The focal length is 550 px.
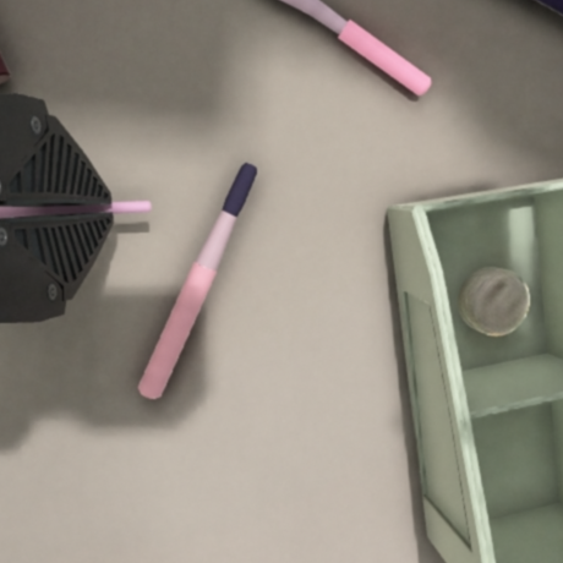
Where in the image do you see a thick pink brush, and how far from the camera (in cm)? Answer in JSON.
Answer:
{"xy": [163, 349], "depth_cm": 23.8}

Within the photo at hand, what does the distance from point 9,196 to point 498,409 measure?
0.636 feet

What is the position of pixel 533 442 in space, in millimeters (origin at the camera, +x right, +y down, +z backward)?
(128, 82, -281)

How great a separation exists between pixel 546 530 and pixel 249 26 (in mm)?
274

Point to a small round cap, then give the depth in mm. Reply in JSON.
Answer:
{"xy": [485, 293], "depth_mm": 254}

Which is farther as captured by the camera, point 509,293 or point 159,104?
point 509,293

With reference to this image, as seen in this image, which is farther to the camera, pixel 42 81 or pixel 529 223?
pixel 529 223

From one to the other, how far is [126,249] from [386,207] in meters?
0.12

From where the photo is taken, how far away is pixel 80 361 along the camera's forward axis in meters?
0.24

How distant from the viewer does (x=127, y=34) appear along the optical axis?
22.8cm

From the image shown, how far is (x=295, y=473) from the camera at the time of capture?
0.875ft

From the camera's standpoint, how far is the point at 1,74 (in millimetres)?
213

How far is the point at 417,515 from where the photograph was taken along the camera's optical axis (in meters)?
0.28

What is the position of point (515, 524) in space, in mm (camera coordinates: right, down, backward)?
(117, 122, -277)

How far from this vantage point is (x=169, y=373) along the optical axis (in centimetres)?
24.2

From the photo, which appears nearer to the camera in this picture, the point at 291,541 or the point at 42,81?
the point at 42,81

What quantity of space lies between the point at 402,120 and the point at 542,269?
100mm

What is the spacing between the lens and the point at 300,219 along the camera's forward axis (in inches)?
9.85

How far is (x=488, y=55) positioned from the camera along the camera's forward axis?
0.832 feet
